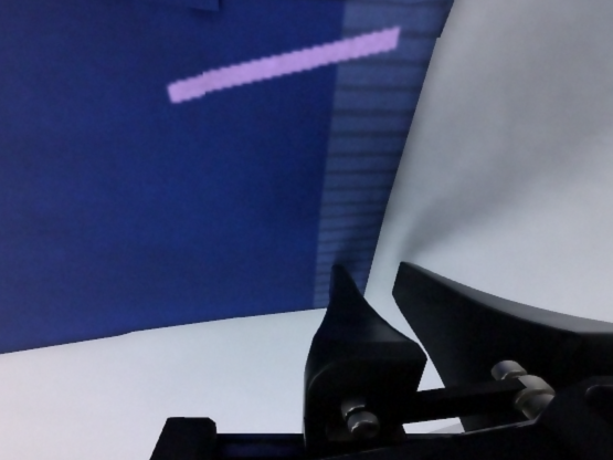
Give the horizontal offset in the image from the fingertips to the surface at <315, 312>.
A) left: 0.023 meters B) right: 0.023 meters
A
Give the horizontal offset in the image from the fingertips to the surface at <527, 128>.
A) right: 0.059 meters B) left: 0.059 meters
A
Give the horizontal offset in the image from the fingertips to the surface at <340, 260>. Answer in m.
Left: 0.014 meters
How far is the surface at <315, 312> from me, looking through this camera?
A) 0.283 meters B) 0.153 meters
B
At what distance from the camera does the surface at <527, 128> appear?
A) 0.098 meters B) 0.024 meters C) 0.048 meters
A
